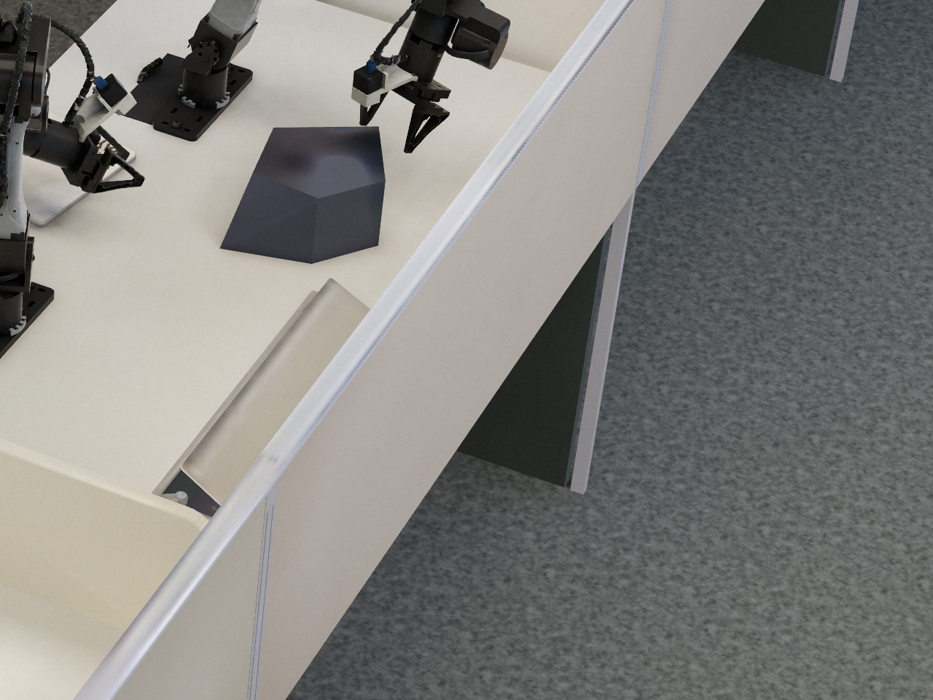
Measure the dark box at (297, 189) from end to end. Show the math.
Physical size: about 18.4 cm
Edges: (247, 184), (383, 199)
Apparent size = sqrt((383 - 247)^2 + (199 - 184)^2) = 137 px
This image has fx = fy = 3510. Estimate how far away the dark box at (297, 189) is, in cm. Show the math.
Depth = focal length * physical size / apparent size = 3510 * 18.4 / 137 = 471.4 cm
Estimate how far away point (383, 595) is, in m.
5.366
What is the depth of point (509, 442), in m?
5.614
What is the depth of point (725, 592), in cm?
545.7
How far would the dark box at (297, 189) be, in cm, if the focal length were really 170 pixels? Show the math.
Depth = focal length * physical size / apparent size = 170 * 18.4 / 137 = 22.8 cm
